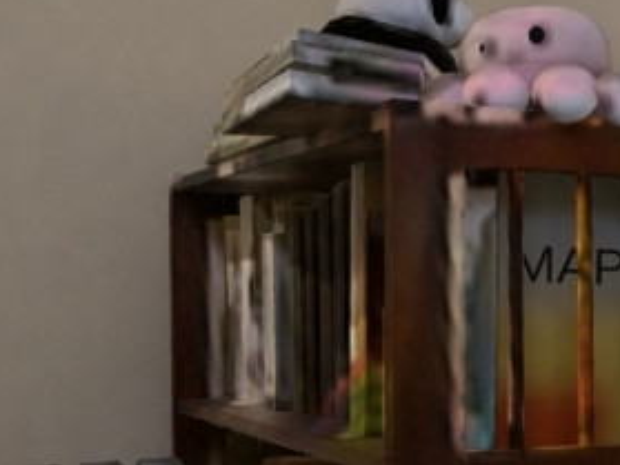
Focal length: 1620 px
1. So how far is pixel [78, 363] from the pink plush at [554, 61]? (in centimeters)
85
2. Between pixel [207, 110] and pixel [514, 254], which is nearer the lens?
pixel [514, 254]
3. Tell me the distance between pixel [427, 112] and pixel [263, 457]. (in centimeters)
82
